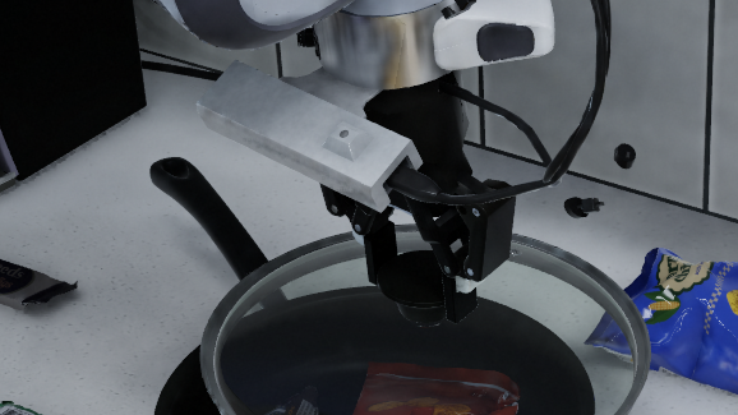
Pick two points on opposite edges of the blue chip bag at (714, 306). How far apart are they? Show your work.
Physical size ≈ 8.6 cm
Edges: (705, 384), (720, 261)
Size in the image = √((720 − 705)² + (384 − 261)²) = 124 px
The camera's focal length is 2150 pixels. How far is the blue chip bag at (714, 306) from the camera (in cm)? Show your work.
Depth = focal length × physical size / size in the image = 2150 × 8.6 / 124 = 149.1 cm
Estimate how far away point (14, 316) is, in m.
1.560
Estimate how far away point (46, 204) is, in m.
1.689
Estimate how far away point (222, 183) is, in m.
1.708
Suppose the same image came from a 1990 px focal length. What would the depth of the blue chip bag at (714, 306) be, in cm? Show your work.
Depth = focal length × physical size / size in the image = 1990 × 8.6 / 124 = 138.0 cm
